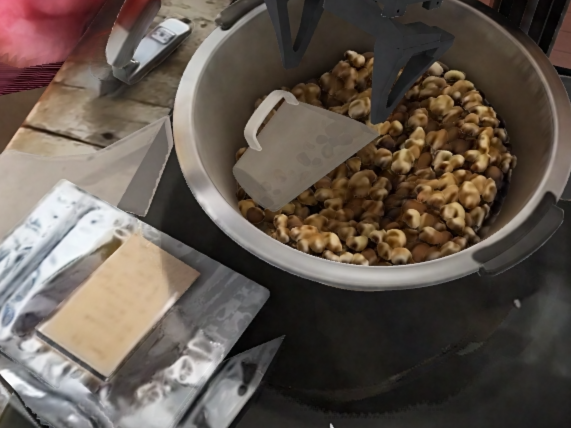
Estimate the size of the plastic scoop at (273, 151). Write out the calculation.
True size: about 9.2 cm
Endpoints: (236, 179), (329, 111)
Apparent size = sqrt((329 - 236)^2 + (179 - 111)^2) = 115 px
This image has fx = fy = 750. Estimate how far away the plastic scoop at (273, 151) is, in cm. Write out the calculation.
Distance from the camera = focal length * true size / apparent size = 750 * 9.2 / 115 = 60.0 cm
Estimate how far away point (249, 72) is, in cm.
65.6
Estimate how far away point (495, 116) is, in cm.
63.1
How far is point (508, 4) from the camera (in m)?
1.05
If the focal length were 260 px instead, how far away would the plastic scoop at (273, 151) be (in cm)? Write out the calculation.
Distance from the camera = focal length * true size / apparent size = 260 * 9.2 / 115 = 20.8 cm
